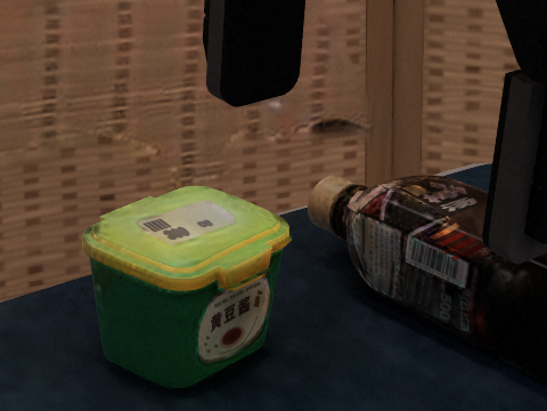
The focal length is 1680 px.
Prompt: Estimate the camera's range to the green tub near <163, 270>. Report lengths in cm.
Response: 79 cm from the camera.

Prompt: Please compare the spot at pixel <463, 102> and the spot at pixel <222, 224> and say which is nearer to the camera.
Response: Should be the spot at pixel <222, 224>.

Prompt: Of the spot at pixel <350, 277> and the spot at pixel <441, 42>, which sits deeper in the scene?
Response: The spot at pixel <441, 42>, I'd say.

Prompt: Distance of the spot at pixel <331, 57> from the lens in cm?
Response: About 156 cm.

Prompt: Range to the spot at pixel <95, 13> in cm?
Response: Depth: 145 cm.

